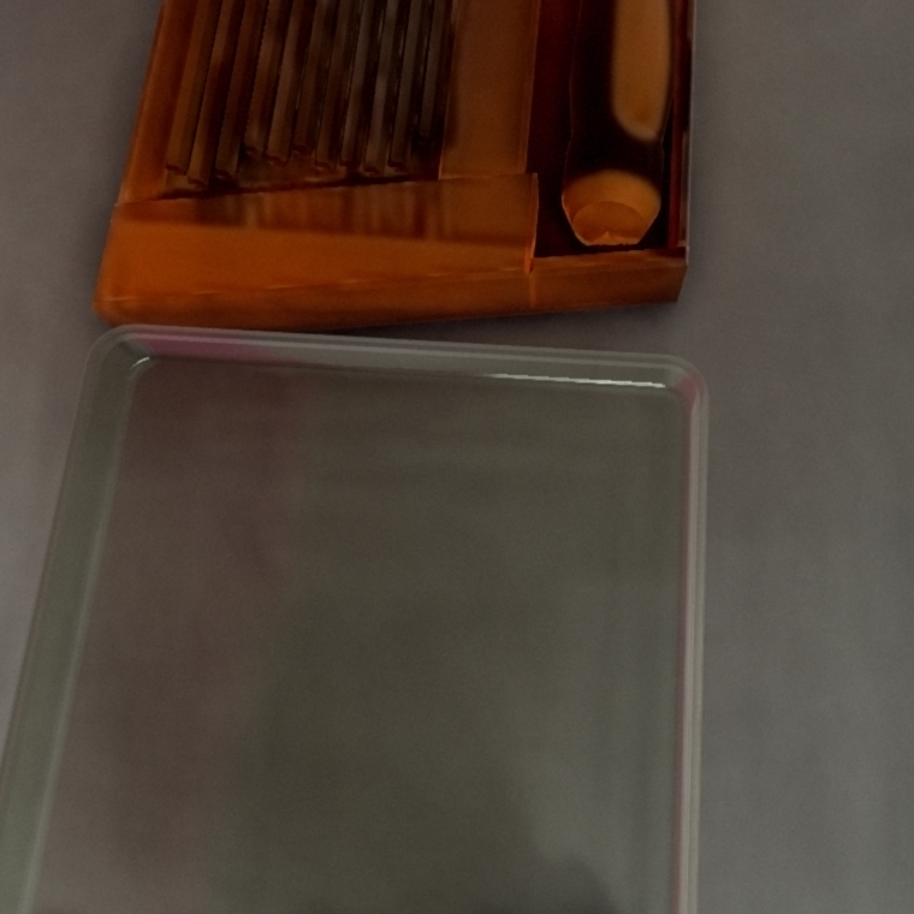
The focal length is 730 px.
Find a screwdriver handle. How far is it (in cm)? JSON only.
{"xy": [619, 43], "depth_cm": 10.6}
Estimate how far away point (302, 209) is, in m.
0.106
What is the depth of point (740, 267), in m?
0.117
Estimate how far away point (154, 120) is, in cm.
11.2
